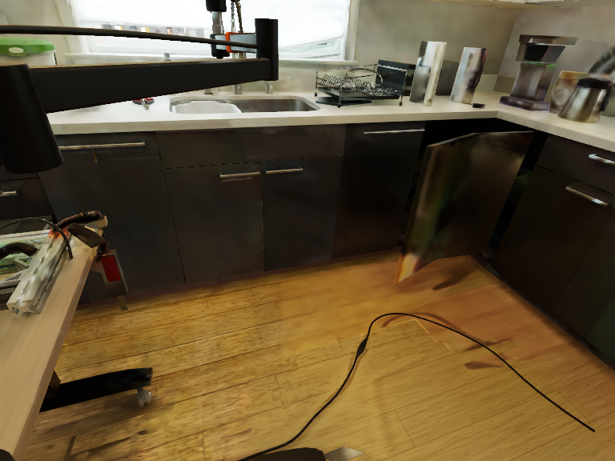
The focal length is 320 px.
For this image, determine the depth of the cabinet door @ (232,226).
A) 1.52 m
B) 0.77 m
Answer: A
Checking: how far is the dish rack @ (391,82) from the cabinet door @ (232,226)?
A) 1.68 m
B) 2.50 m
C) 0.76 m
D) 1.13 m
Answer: D
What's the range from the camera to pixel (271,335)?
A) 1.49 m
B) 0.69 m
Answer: A
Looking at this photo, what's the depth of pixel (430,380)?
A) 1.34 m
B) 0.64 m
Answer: A
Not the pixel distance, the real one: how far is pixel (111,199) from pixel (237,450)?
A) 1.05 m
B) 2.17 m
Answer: A
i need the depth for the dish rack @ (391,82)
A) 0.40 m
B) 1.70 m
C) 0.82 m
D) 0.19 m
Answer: B
